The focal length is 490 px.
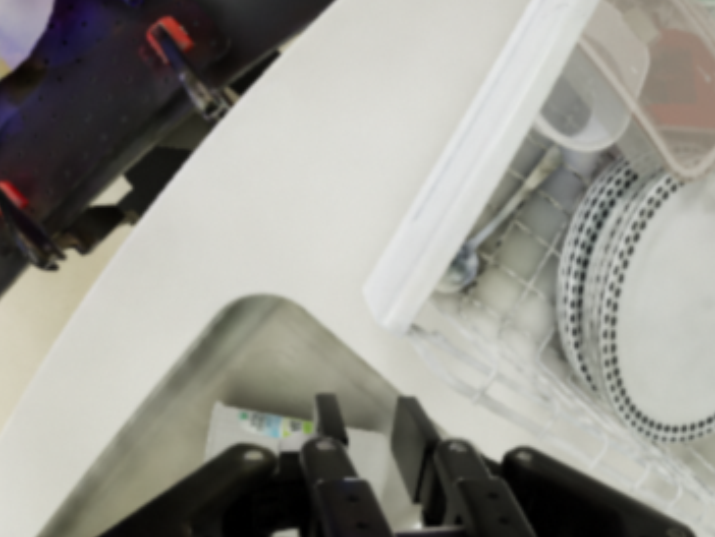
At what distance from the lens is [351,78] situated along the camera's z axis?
36.6 centimetres

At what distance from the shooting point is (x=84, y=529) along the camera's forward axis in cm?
57.7

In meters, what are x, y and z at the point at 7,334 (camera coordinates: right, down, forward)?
(-1.046, 0.176, 1.196)

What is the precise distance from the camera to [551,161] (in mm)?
381

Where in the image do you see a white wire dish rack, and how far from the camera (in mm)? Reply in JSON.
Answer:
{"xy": [522, 88], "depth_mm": 248}

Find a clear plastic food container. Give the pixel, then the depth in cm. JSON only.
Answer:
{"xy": [652, 21], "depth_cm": 31.4}

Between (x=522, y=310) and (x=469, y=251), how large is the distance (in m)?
0.08

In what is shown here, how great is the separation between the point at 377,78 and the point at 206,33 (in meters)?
0.15

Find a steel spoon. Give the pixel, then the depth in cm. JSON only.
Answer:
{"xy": [461, 269], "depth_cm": 39.3}

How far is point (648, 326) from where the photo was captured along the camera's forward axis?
36.1 centimetres

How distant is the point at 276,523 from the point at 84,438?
39.6 cm

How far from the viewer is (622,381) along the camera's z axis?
0.36 m

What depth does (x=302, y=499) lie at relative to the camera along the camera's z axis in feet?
0.37

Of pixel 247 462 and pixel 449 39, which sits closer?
pixel 247 462

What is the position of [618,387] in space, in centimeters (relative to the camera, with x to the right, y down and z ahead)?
(21.7, 9.2, 35.9)

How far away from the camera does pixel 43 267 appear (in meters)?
0.37

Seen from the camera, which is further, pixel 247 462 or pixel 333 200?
pixel 333 200

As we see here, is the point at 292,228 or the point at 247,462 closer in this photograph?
the point at 247,462

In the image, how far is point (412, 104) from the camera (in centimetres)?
37.4

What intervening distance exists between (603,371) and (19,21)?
1.764ft
